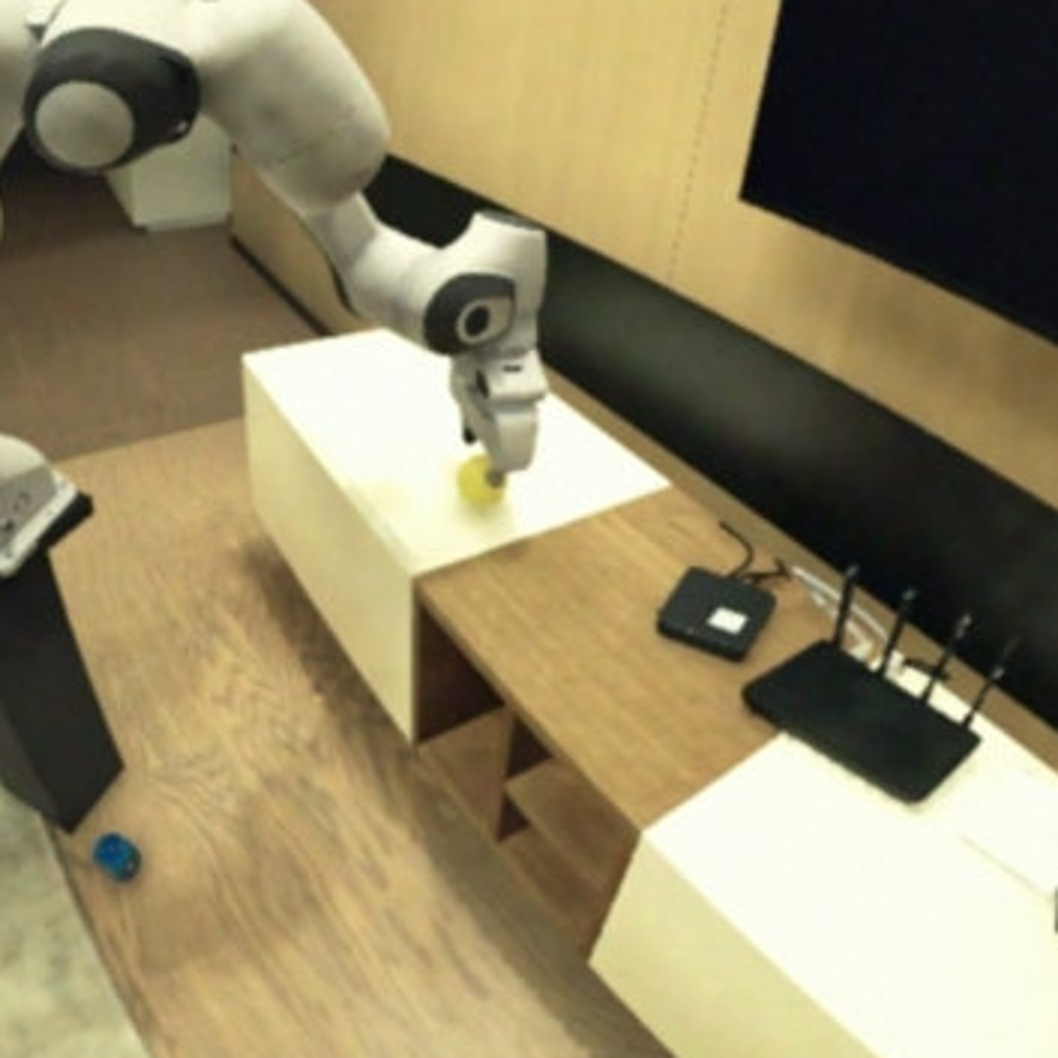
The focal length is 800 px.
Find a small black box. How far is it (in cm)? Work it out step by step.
Location: (714, 606)
Opposite edges: (668, 596), (761, 631)
Apparent size = sqrt((761 - 668)**2 + (631 - 596)**2) = 99 px
True size ~ 10.5 cm
Distance = focal length * true size / apparent size = 800 * 10.5 / 99 = 84.8 cm
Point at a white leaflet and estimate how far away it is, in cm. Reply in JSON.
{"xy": [1050, 837], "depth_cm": 61.8}
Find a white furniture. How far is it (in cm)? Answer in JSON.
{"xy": [696, 957], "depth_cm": 59.1}
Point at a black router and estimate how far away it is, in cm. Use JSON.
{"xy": [852, 726], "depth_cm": 70.5}
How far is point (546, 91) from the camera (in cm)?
123.6
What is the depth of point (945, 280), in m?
0.69
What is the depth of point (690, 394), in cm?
114.4
